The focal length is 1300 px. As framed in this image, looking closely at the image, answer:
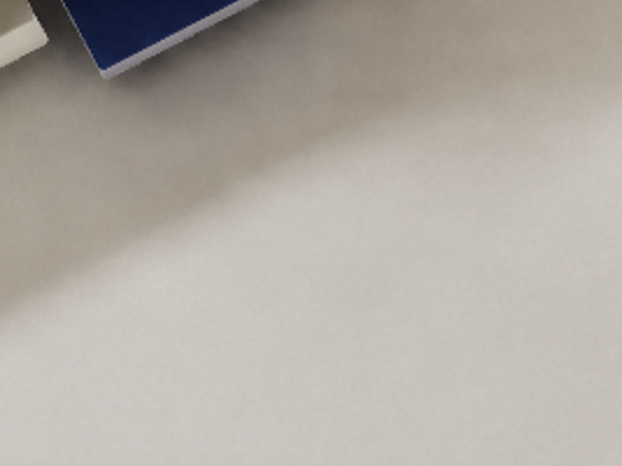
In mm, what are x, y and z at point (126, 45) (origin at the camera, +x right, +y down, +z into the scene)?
(-35, -36, 247)

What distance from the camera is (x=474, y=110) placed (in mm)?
272

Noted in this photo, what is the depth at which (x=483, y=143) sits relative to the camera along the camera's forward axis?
27.2 centimetres

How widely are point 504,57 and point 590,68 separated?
0.019 m

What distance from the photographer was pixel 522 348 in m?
0.273

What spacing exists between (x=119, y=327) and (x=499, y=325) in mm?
78

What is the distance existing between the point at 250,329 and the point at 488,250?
0.052 meters

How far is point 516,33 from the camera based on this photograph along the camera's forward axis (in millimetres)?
273

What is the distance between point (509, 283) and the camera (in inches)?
10.73

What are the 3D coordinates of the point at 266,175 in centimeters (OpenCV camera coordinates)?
(-0.9, -1.2, 26.7)

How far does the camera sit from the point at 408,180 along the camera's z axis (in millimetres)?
270

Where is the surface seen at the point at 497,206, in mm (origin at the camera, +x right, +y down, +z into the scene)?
(39, -6, 272)

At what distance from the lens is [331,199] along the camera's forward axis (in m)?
0.269

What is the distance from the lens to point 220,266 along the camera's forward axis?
266 millimetres

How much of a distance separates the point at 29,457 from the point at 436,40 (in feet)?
0.391

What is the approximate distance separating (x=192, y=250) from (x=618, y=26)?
0.101 metres

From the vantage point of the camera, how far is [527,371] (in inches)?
10.74
